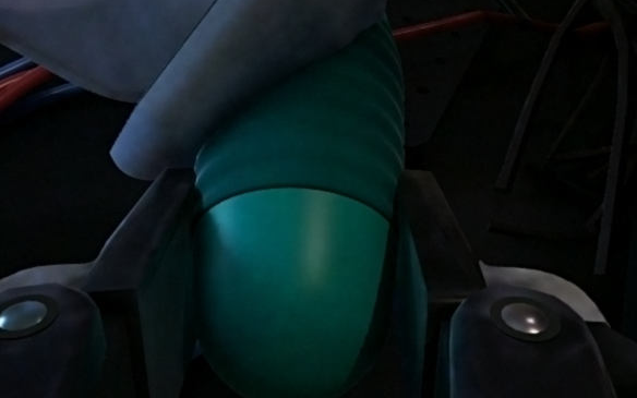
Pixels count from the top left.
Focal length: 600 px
Depth reading at the teal handled hand controller seen at (x=277, y=214)? Tell me briefly.
About 7.5cm.
Which one is more distant from the lens: the spot at pixel (x=600, y=182) or the spot at pixel (x=420, y=384)? Tell me briefly.
The spot at pixel (x=600, y=182) is more distant.
Does the camera see the spot at pixel (x=478, y=213) at a greater distance than the spot at pixel (x=266, y=40)? Reply YES or NO.
YES
Using depth, how far is the spot at pixel (x=589, y=121) from the teal handled hand controller seen at (x=277, y=214)? Tell me briefly.
Straight line: 23.7cm.
camera to the spot at pixel (x=502, y=56) distance pls
Tell me briefly.
It's 30.1cm away.
Depth-wise, which is further back, the spot at pixel (x=589, y=121) or the spot at pixel (x=311, y=41)? Tell me briefly.
The more distant is the spot at pixel (x=589, y=121).
